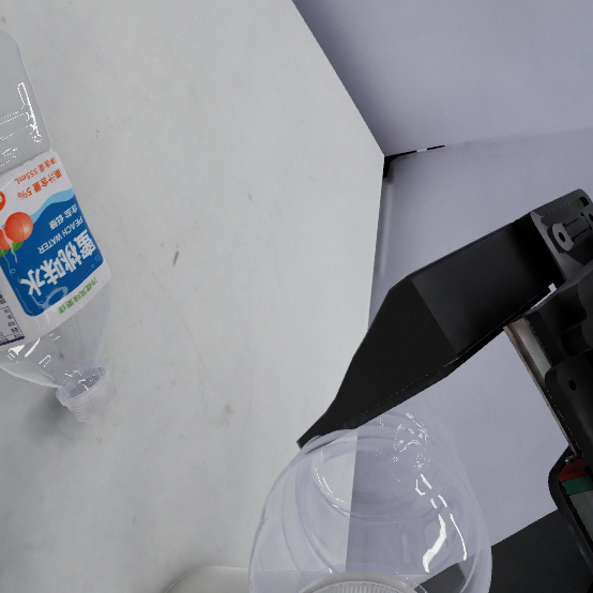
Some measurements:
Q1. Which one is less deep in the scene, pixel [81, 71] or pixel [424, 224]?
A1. pixel [81, 71]

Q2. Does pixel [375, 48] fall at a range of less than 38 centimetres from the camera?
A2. no

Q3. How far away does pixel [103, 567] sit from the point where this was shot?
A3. about 31.1 centimetres

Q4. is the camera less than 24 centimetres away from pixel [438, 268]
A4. yes

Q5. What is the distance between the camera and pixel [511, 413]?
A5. about 61.8 centimetres

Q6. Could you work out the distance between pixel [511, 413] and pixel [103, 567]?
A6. about 48.4 centimetres

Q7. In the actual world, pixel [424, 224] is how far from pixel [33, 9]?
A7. about 62.2 centimetres

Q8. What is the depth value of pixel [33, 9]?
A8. about 30.6 centimetres

